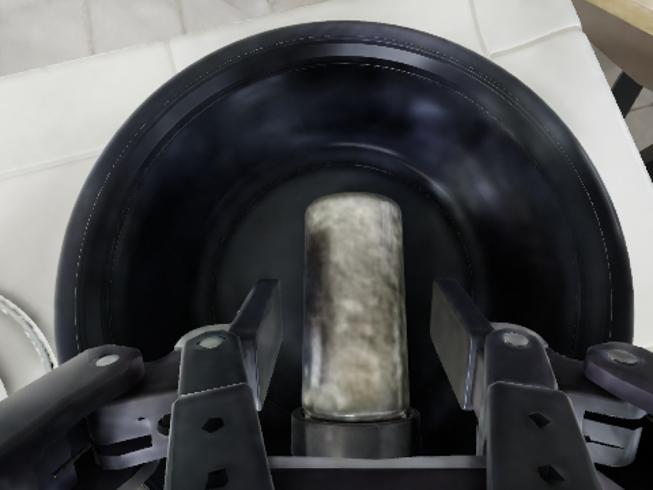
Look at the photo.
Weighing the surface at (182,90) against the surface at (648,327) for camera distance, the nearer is the surface at (182,90).
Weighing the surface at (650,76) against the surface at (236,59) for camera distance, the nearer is the surface at (236,59).
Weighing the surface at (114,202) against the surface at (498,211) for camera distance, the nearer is the surface at (114,202).
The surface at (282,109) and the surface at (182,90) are 1.6 inches apart.
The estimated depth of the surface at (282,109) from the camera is 6.2 inches.
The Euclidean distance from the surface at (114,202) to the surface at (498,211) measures 5.6 inches.
